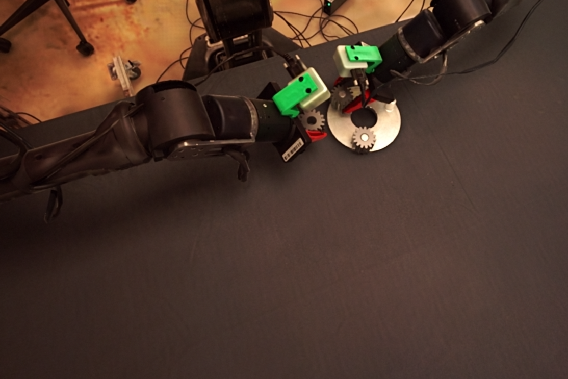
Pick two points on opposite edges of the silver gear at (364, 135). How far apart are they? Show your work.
True size ≈ 4.4 cm
Edges: (358, 149), (369, 127)
Size in pixels = √((369 - 358)² + (149 - 127)²) = 25 px
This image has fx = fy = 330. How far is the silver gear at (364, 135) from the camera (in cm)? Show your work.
Distance = focal length × true size / size in pixels = 330 × 4.4 / 25 = 58.1 cm
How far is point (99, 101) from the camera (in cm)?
159.0
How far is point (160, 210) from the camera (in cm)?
54.3
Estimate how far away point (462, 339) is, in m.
0.504
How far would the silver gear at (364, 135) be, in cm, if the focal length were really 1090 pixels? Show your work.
Distance = focal length × true size / size in pixels = 1090 × 4.4 / 25 = 191.8 cm
